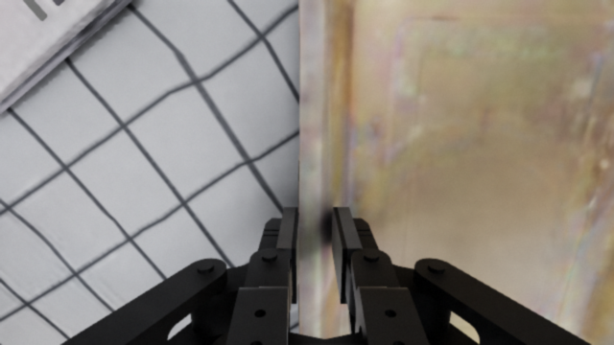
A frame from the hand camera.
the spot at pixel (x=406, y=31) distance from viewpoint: 13.6 cm
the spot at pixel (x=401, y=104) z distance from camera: 14.5 cm
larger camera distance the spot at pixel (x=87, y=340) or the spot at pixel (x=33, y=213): the spot at pixel (x=33, y=213)
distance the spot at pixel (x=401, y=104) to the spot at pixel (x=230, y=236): 10.9 cm
